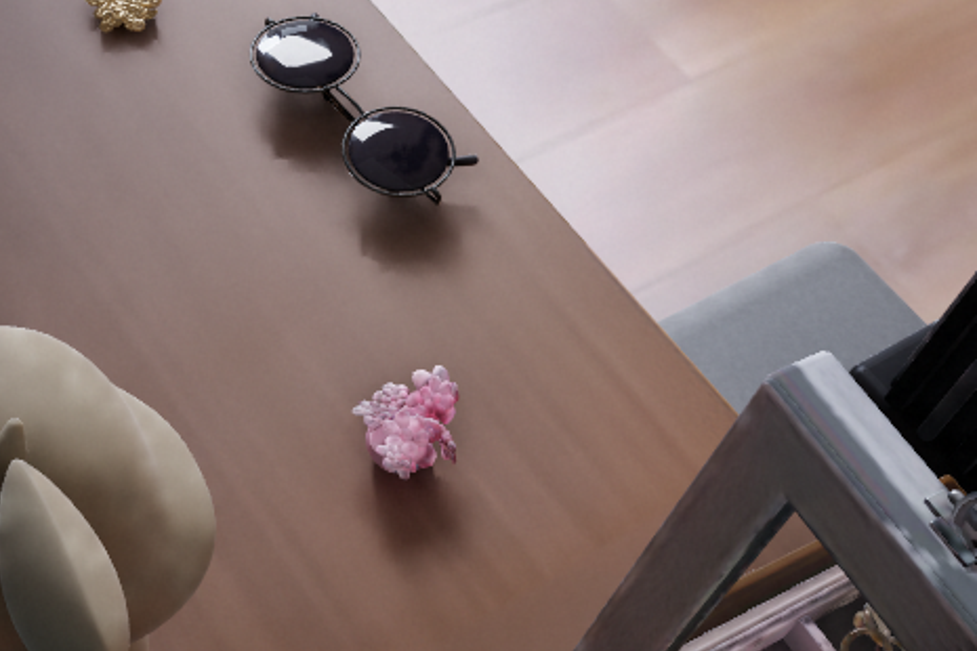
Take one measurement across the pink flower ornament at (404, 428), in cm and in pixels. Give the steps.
Physical size ≈ 3.9 cm
Opposite edges: (365, 443), (453, 410)
Apparent size = √((453 - 365)² + (443 - 410)²) = 94 px
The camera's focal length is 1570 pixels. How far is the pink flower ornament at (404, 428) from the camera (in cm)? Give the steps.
Depth = focal length × physical size / apparent size = 1570 × 3.9 / 94 = 65.1 cm
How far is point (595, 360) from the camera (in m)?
0.691
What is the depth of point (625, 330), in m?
0.702
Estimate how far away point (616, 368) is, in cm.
69.0
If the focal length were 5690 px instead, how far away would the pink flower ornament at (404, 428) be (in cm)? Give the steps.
Depth = focal length × physical size / apparent size = 5690 × 3.9 / 94 = 236.1 cm
